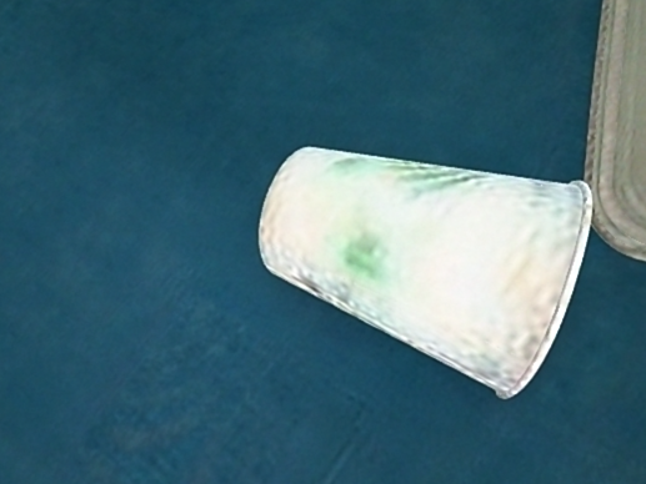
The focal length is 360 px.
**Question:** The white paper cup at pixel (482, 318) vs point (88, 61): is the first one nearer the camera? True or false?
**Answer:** True.

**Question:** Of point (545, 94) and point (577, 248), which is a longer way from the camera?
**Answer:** point (545, 94)

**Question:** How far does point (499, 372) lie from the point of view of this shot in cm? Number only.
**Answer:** 8.9

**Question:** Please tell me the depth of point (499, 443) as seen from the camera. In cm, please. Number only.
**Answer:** 12.7

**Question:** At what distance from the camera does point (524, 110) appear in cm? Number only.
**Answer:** 16.3

